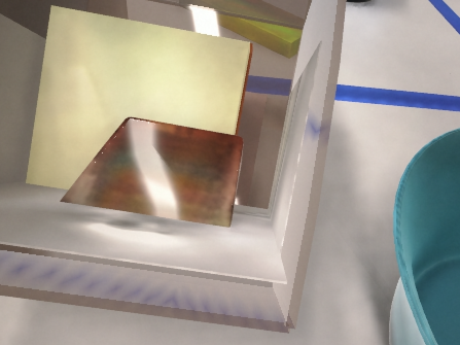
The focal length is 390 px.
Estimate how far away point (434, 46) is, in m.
0.402
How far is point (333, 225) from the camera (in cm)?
21.0
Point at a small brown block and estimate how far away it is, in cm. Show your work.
Position in the image: (167, 168)
Endpoints: (92, 158), (238, 181)
Apparent span = √((238 - 92)² + (181 - 158)²) = 148 px
Physical span ≈ 5.0 cm
Depth = focal length × physical span / apparent span = 390 × 5.0 / 148 = 13.2 cm
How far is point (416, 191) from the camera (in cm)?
14.7
